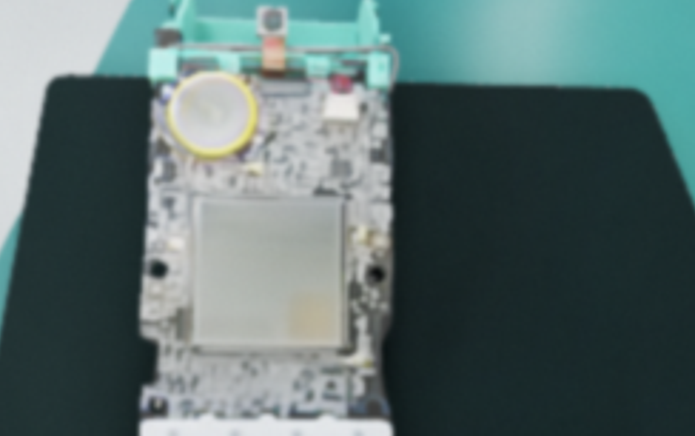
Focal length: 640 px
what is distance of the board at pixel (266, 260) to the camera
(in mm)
The depth at the board at pixel (266, 260) is 170 millimetres.
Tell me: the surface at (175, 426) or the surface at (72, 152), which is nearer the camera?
In the comparison between the surface at (175, 426) and the surface at (72, 152), the closer to the camera is the surface at (175, 426).
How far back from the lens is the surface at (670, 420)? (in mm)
The range from the camera to the surface at (670, 420) is 195 millimetres.
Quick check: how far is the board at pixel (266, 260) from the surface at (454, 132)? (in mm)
The straight-line distance between the board at pixel (266, 260) and the surface at (454, 132) is 100 millimetres.
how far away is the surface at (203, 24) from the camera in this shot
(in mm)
The surface at (203, 24) is at a depth of 229 millimetres.
